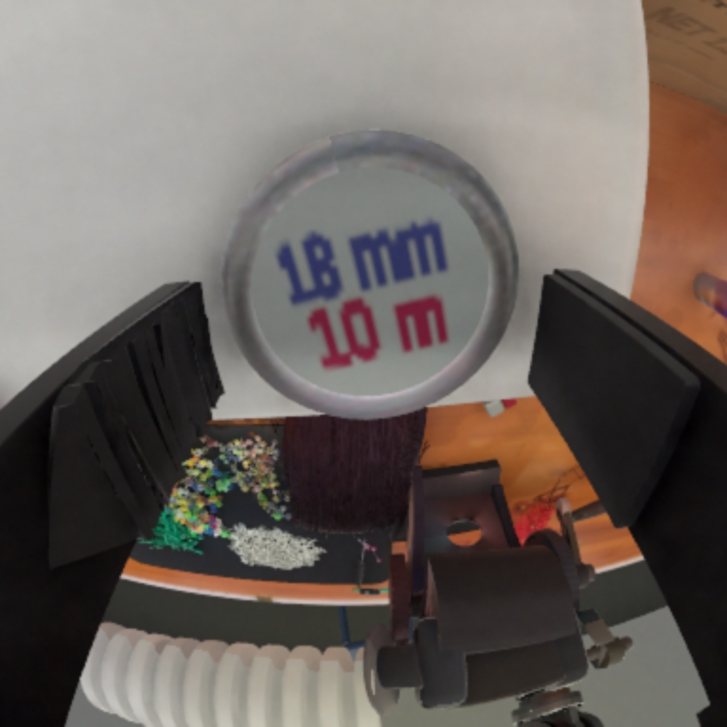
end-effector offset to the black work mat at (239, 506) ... Left 4.2 inches, down 8.1 inches and forward 4.9 inches.
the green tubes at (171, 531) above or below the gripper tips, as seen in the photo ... Below.
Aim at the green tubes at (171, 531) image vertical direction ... Down.
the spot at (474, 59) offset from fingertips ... Right 0.9 inches, up 2.4 inches and forward 0.6 inches.
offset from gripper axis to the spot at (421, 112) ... Right 0.4 inches and up 1.9 inches.
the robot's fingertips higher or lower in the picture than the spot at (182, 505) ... Higher.
